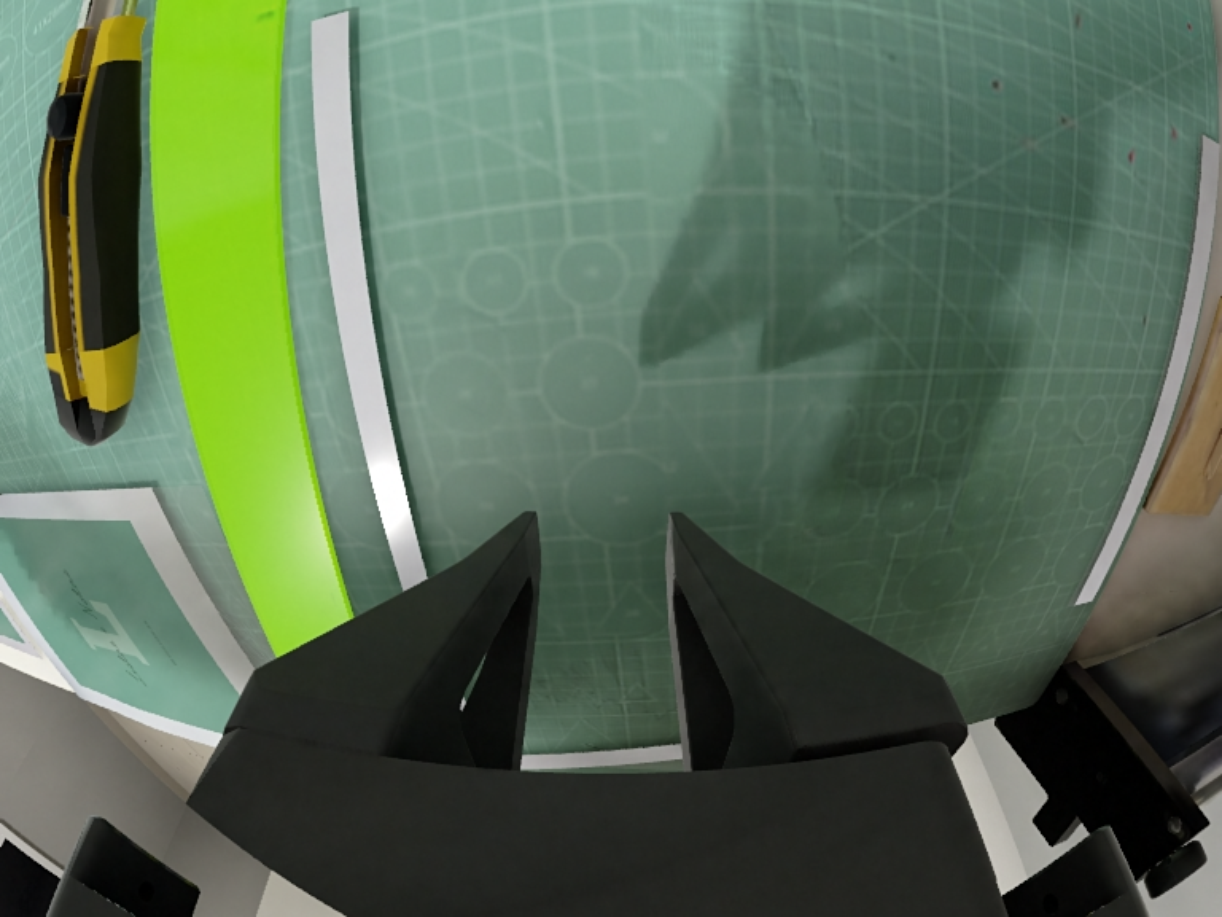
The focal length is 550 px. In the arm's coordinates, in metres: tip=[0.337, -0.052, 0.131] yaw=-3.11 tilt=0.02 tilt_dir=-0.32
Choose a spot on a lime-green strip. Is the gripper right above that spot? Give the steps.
Lime-green strip: pixel (260, 430)
Spot straight below the gripper: (607, 444)
Error right in the image ≈ -0.111 m
Error up in the image ≈ 0.007 m
Image right, in the arm's axes = (cos(yaw), sin(yaw)) = (cos(-3.11), sin(-3.11)) = (-1.000, -0.032)
Image up, in the arm's axes = (-sin(yaw), cos(yaw)) = (0.032, -1.000)
Move = error right · image right + error up · image up = -0.111 · (-1.000, -0.032) + 0.007 · (0.032, -1.000) = (0.111, -0.003) m
Goal = tip + move = (0.337, -0.052) + (0.111, -0.003) = (0.448, -0.055) m
Distance to move = √(0.111² + (-0.003)²) = 0.111 m
Lined up (within 0.02 m)? 0.111 ≥ 0.02, so no
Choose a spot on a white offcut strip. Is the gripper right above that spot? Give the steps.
White offcut strip: pixel (408, 569)
Spot straight below the gripper: (607, 444)
Error right in the image ≈ -0.069 m
Error up in the image ≈ -0.048 m
Image right, in the arm's axes = (cos(yaw), sin(yaw)) = (cos(-3.11), sin(-3.11)) = (-1.000, -0.032)
Image up, in the arm's axes = (-sin(yaw), cos(yaw)) = (0.032, -1.000)
Move = error right · image right + error up · image up = -0.069 · (-1.000, -0.032) + (-0.048) · (0.032, -1.000) = (0.067, 0.050) m
Goal = tip + move = (0.337, -0.052) + (0.067, 0.050) = (0.404, -0.002) m
Distance to move = √(0.067² + 0.050²) = 0.084 m
Lined up (within 0.02 m)? 0.084 ≥ 0.02, so no
